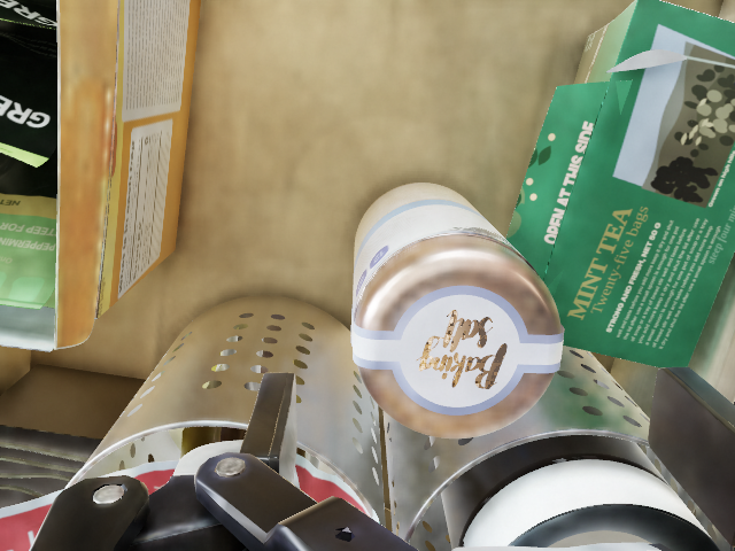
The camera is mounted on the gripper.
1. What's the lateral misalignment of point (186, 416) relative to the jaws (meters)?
The lateral offset of point (186, 416) from the gripper fingertips is 0.083 m to the left.
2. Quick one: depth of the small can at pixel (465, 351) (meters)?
As far as I can tell, the small can at pixel (465, 351) is 0.198 m from the camera.
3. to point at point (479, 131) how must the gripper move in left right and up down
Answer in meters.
The lateral and vertical move bringing the gripper in line with point (479, 131) is 0.034 m to the right and 0.050 m up.
